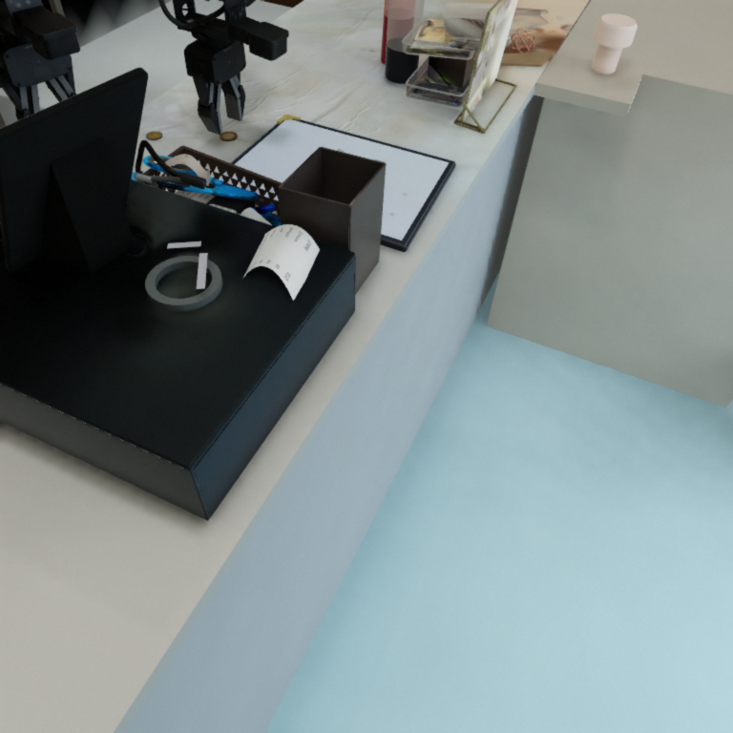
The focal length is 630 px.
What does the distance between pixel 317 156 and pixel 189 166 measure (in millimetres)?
203

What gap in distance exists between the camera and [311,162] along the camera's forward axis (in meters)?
0.761

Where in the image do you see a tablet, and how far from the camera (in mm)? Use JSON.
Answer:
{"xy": [45, 180], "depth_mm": 601}

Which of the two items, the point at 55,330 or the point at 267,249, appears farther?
the point at 267,249

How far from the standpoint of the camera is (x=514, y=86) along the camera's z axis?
4.018ft

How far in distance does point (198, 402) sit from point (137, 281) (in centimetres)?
18.9

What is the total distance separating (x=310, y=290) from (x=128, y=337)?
0.192 metres

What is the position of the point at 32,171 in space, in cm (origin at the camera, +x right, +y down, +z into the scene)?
(-30.5, -17.9, 57.5)

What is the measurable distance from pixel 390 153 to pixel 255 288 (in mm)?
470

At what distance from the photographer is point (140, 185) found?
0.799m

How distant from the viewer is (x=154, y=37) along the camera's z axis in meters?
1.841

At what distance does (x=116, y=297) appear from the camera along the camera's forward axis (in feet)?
2.172

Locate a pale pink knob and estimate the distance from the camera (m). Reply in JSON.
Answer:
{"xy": [618, 28], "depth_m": 1.206}

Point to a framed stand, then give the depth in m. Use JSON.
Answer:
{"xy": [500, 13], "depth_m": 1.059}

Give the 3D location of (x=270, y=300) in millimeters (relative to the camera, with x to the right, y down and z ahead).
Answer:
(-102, -71, 668)

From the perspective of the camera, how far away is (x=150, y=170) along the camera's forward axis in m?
0.866

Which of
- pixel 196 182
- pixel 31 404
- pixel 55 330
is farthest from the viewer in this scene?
pixel 196 182

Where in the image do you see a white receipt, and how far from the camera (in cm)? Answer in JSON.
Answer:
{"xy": [286, 240], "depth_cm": 70.9}

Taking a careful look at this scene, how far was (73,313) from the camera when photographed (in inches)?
25.35

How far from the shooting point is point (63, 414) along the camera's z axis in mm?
569

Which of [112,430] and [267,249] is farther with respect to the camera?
[267,249]
